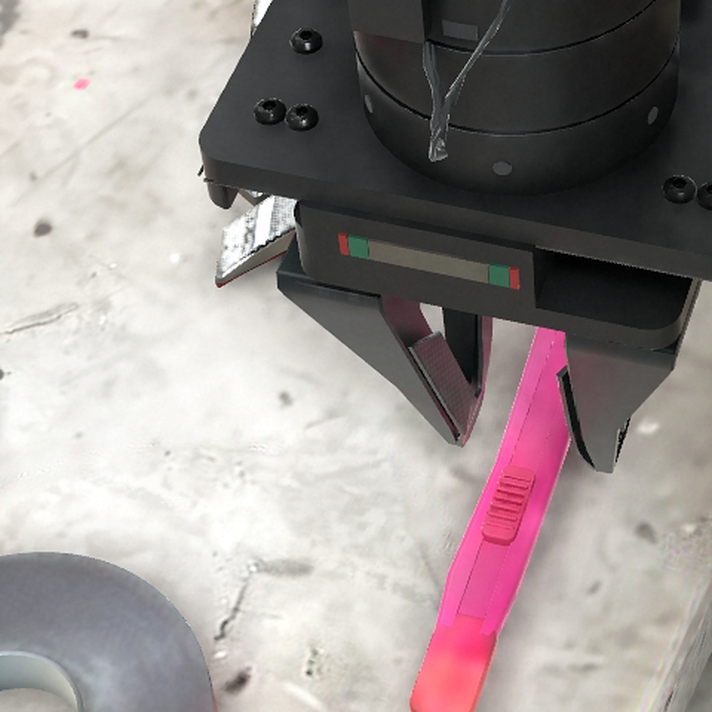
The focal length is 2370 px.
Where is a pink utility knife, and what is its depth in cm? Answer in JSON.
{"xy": [478, 613], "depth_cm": 49.9}
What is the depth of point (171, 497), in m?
0.525
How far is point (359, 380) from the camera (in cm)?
54.4
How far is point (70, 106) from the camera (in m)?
0.599
